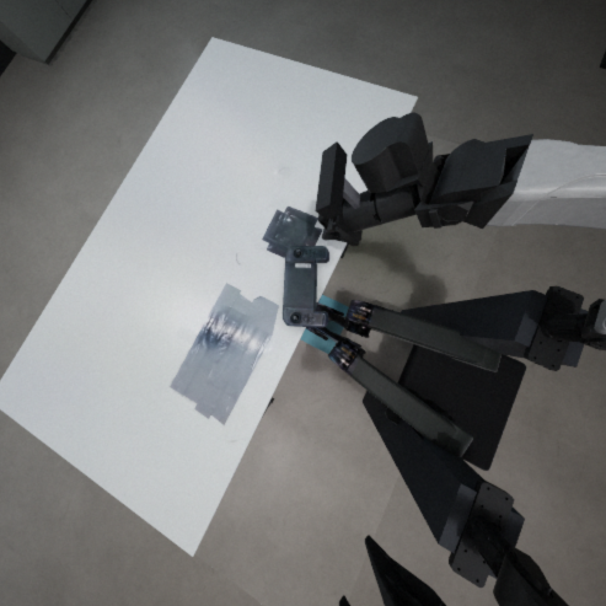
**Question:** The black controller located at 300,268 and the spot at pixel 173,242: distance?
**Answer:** approx. 40.7 centimetres

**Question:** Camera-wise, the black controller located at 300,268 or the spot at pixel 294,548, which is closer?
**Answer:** the black controller located at 300,268

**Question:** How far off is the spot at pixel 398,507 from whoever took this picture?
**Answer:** approx. 109.7 centimetres

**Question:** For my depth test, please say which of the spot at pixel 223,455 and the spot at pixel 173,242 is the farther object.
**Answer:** the spot at pixel 173,242

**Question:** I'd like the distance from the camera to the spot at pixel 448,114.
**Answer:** approx. 131.8 centimetres

